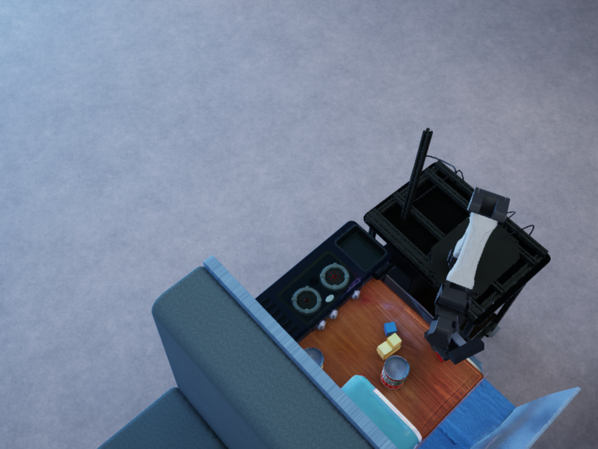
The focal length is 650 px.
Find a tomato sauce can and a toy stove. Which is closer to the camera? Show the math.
Tomato sauce can: pixel (397, 366), depth ≈ 173.1 cm
Toy stove: pixel (328, 273), depth ≈ 190.7 cm
Comparison: 173.1 < 190.7
Closer to the camera: tomato sauce can
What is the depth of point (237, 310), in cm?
156.5
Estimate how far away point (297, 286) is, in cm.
188.7
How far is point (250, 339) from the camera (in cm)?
152.7
